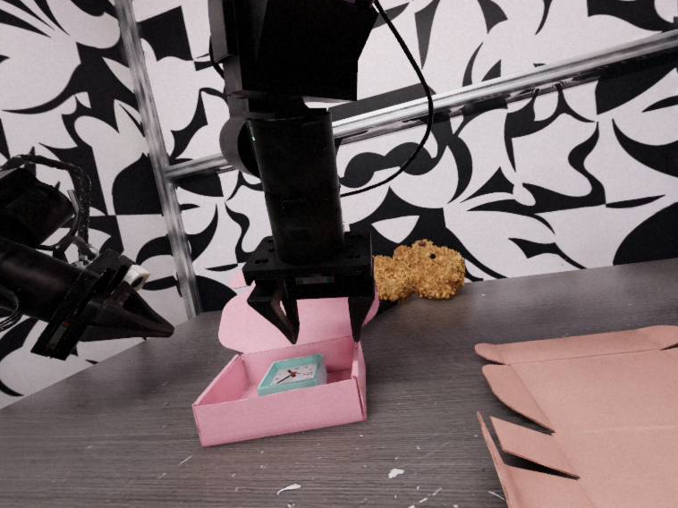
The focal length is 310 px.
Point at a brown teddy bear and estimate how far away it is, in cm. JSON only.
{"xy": [447, 277], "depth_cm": 56.4}
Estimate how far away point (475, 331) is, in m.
0.427
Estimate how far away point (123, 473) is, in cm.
26.6
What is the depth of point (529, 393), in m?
0.271
